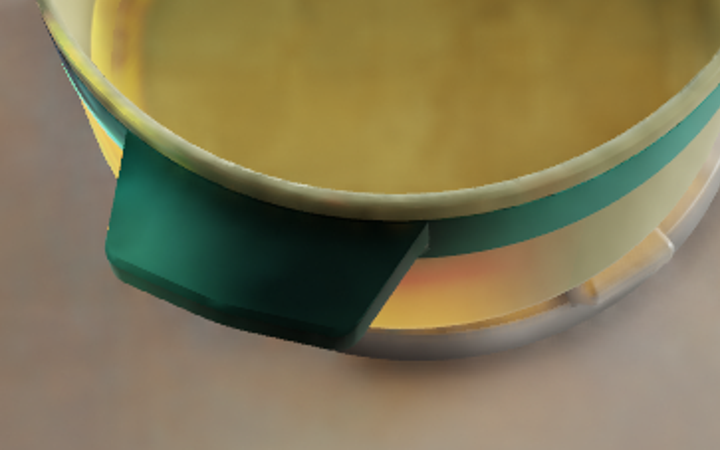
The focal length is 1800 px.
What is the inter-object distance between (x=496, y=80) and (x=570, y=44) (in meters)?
0.02

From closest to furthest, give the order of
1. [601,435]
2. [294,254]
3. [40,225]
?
[294,254] → [601,435] → [40,225]

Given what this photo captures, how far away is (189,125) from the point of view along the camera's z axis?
0.34 meters

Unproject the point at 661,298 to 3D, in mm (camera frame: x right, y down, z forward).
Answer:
(58, 14, 348)

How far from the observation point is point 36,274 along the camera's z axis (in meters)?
0.35

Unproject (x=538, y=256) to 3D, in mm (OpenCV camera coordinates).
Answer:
(28, 5, 289)

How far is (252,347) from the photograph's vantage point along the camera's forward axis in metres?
0.35

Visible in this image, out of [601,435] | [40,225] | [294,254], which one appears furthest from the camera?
[40,225]

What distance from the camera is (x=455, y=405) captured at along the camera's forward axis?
0.34 m

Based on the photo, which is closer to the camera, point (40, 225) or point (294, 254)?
point (294, 254)

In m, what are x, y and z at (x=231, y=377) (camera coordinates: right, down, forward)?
(-0.025, 0.029, 0.344)

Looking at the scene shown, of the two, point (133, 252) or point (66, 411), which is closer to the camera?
point (133, 252)

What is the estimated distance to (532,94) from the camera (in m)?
0.34

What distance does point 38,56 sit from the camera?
37.6cm

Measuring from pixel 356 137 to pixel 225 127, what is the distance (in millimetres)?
25

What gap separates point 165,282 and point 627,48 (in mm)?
117

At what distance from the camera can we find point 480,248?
0.28 metres

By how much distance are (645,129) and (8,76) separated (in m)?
0.16

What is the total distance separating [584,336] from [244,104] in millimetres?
78

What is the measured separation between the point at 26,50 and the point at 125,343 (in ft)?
0.23

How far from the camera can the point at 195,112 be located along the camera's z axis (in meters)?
0.34

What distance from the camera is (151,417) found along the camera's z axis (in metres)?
0.34
